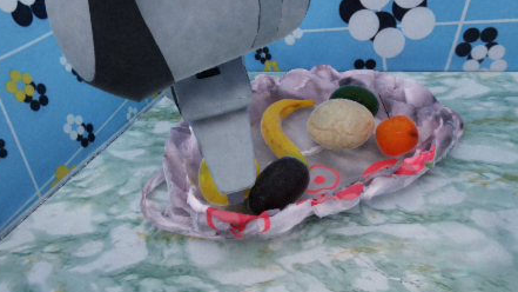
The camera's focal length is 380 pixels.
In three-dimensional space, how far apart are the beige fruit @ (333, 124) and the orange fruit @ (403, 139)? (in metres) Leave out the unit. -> 0.087
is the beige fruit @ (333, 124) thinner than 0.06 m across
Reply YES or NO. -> NO
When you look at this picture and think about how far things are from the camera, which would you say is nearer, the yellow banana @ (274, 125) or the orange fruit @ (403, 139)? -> orange fruit
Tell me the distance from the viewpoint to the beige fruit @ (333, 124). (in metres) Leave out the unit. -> 0.498
